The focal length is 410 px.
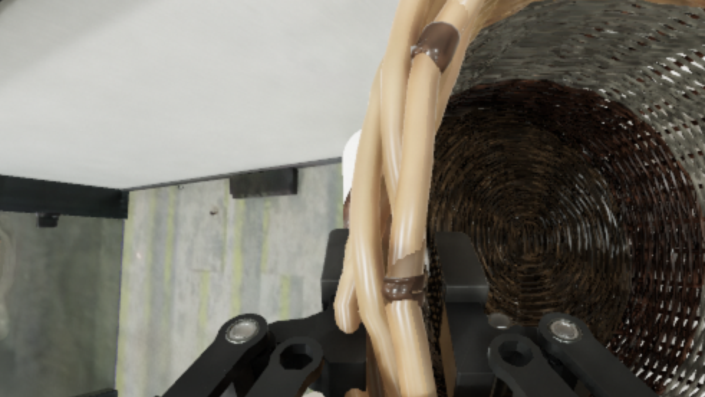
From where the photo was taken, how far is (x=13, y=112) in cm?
105.5

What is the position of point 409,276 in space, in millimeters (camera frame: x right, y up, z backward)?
(9, -12, -62)

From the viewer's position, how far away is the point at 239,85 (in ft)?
2.75

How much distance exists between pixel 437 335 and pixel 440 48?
2.10 inches

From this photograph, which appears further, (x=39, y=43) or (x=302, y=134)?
(x=302, y=134)

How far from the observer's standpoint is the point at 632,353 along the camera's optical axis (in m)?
0.39

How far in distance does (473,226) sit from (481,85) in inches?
4.68

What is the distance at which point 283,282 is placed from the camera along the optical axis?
1.54 m

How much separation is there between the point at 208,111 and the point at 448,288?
101.0 centimetres

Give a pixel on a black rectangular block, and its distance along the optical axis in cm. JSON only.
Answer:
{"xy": [273, 186], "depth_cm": 158.4}

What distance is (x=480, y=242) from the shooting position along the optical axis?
35.2 centimetres

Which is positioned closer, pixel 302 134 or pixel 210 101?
pixel 210 101

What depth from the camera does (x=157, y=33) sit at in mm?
658

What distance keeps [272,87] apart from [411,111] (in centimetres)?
81.6

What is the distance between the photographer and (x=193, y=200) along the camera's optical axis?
193.1cm

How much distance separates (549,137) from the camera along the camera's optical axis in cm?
39.8

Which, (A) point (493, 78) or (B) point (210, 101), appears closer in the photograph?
(A) point (493, 78)

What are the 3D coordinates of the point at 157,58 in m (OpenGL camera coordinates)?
(-0.329, 0.236, -0.738)
